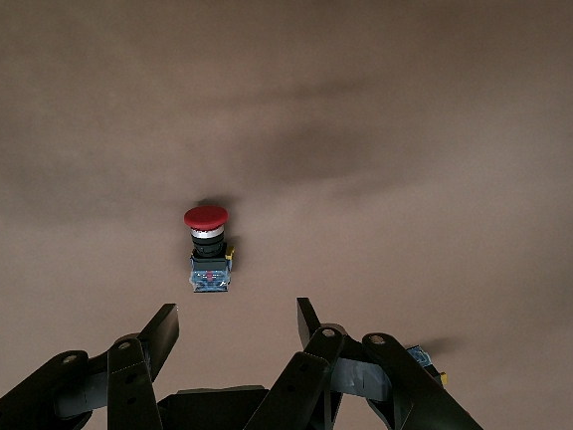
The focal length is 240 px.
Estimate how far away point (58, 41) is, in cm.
17.8
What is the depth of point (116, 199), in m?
0.224
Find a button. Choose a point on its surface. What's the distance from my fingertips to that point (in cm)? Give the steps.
Where the fingertips would meet: pixel (240, 312), depth ≈ 15.6 cm
Button: pixel (216, 272), depth ≈ 22.1 cm
Ahead = object depth − fingertip depth = 22.1 − 15.6 = 6.5 cm
Right of the fingertips ≈ -2.8 cm
Down from the fingertips ≈ -1.0 cm
Straight-line distance = √(ahead² + right² + down²) = √(6.5² + (-2.8)² + (-1.0)²) = 7.1 cm
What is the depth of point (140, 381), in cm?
7.6
